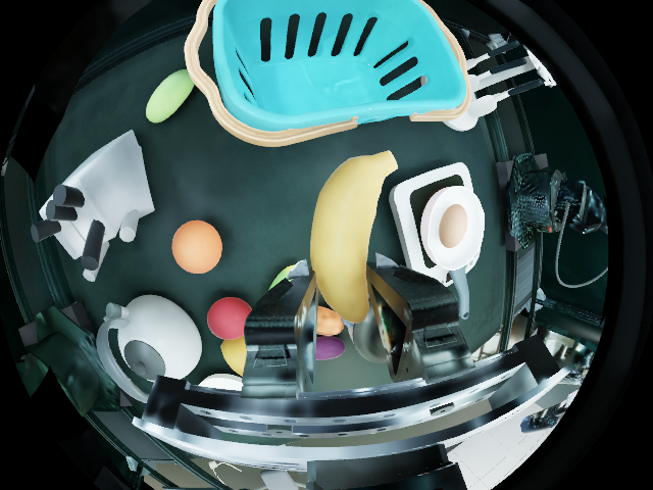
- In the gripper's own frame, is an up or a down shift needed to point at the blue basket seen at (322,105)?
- up
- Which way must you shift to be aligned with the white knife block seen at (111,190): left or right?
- left
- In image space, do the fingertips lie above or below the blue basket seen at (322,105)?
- below
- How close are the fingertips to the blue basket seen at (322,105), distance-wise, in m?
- 0.235 m
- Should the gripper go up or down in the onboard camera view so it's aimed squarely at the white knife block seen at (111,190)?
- up
